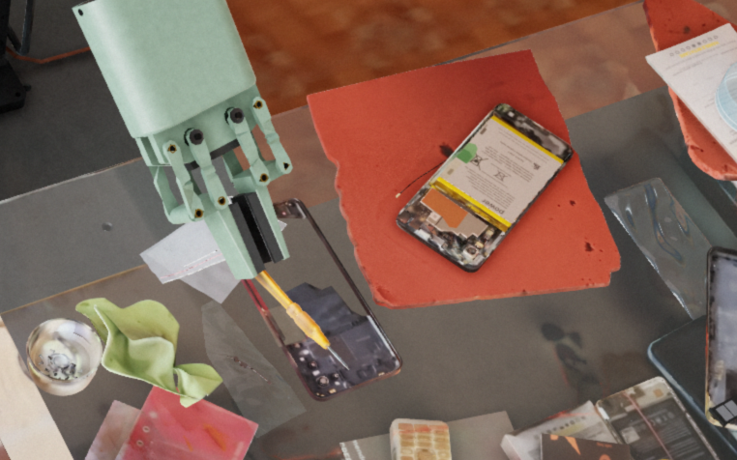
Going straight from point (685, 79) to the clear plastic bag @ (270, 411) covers 0.5 m.
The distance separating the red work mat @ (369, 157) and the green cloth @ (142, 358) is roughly 0.3 m.
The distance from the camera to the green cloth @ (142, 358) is 1.3 m.
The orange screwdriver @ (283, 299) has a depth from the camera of 1.3 m.
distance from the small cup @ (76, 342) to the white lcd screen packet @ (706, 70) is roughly 0.6 m
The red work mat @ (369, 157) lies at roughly 1.5 m from the camera.
